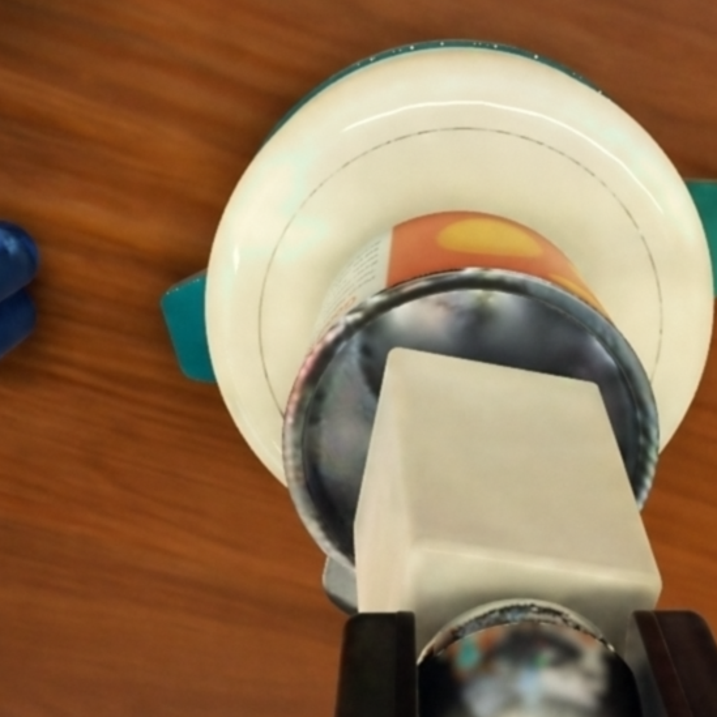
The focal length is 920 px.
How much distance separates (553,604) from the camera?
0.312 ft

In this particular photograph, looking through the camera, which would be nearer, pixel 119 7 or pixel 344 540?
pixel 344 540

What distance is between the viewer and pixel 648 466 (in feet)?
0.51

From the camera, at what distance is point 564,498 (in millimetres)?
110

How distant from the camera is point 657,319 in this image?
20.3 centimetres

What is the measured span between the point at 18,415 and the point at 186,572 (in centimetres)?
7.2

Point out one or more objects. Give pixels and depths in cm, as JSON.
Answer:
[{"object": "white shaker", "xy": [517, 630], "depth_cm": 8.8}]

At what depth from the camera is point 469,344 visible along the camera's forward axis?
0.513ft

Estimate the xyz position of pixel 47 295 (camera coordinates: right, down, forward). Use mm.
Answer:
(-89, -18, 274)

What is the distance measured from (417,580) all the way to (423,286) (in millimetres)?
61

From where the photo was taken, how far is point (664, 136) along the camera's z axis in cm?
24.9

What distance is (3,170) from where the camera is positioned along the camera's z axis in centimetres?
26.3

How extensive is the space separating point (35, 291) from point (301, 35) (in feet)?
0.34

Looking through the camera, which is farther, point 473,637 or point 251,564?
point 251,564

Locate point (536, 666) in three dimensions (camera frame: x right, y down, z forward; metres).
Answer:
(0.017, 0.029, 0.084)

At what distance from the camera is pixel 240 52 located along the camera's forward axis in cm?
24.9

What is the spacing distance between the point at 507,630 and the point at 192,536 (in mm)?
222

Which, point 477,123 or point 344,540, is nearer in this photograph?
point 344,540
